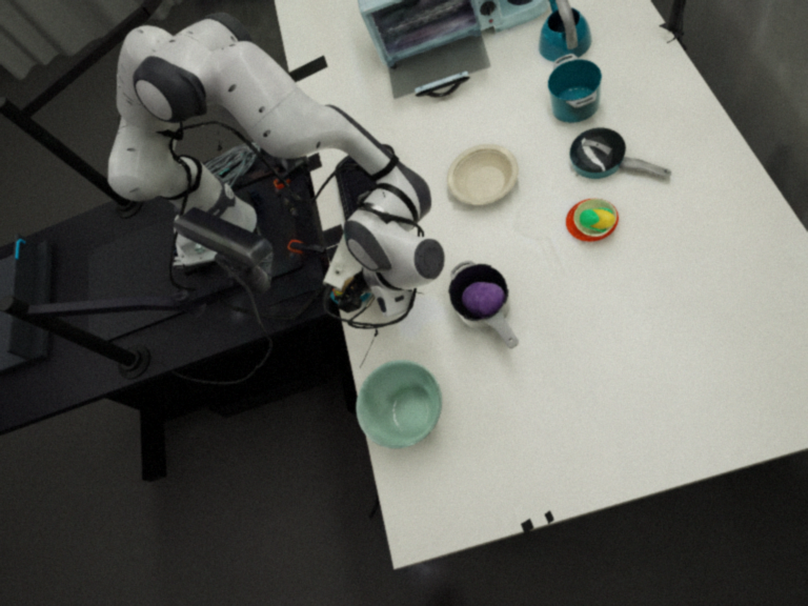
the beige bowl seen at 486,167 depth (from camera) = 1.39 metres.
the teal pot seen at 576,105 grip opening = 0.12 metres.
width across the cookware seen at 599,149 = 0.11 metres.
